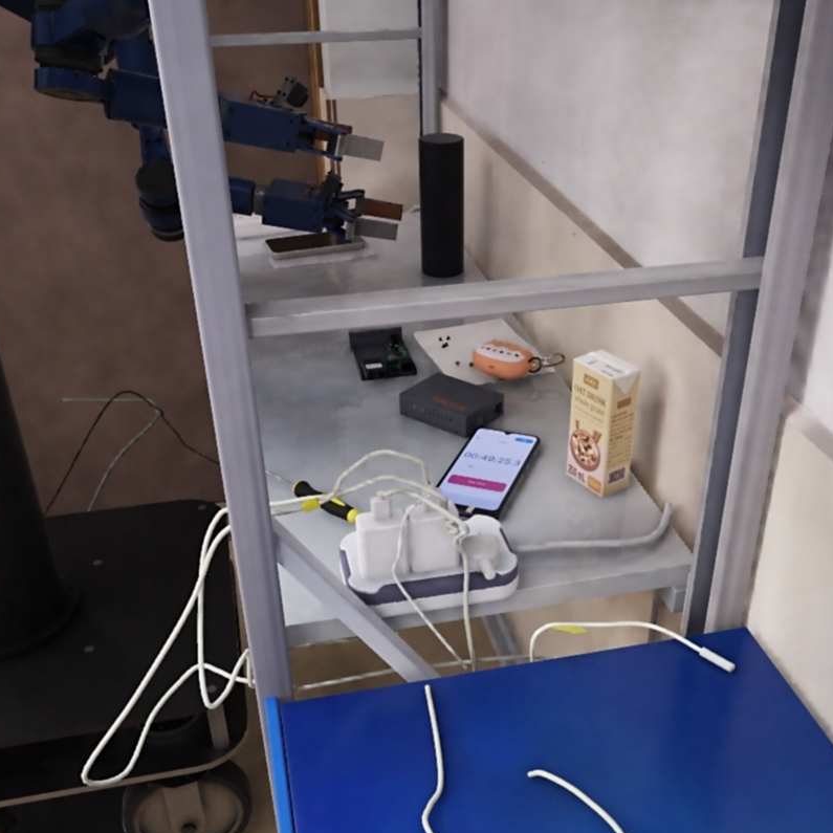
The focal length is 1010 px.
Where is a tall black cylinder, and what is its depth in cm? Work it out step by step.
Pixel: (439, 219)
Endpoints: (441, 171), (441, 277)
Apparent span = 277 - 171 = 106 px
Actual span: about 15.5 cm
Depth = focal length * actual span / apparent span = 1010 * 15.5 / 106 = 147.7 cm
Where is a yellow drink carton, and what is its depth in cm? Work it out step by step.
Pixel: (597, 390)
Endpoints: (598, 495), (607, 352)
Apparent span = sqrt((607 - 598)^2 + (495 - 352)^2) = 143 px
Actual span: about 14.1 cm
Depth = focal length * actual span / apparent span = 1010 * 14.1 / 143 = 99.6 cm
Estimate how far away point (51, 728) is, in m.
1.193
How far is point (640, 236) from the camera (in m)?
1.017
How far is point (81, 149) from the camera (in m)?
1.841
